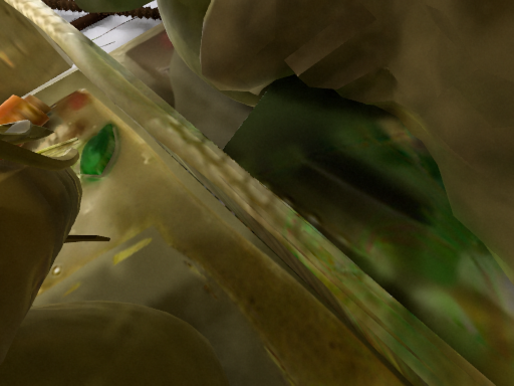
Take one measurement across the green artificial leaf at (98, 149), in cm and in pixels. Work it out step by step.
Real size ≈ 2.1 cm
Edge pixels: (85, 143), (111, 156)
Apparent size = √((111 - 85)² + (156 - 143)²) = 29 px
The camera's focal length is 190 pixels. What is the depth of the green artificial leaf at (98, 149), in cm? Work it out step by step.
Depth = focal length × real size / apparent size = 190 × 2.1 / 29 = 13.8 cm
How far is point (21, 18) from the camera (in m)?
0.129
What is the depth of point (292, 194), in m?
0.075
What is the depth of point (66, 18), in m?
0.203
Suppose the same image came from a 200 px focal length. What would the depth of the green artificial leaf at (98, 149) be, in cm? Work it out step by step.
Depth = focal length × real size / apparent size = 200 × 2.1 / 29 = 14.5 cm
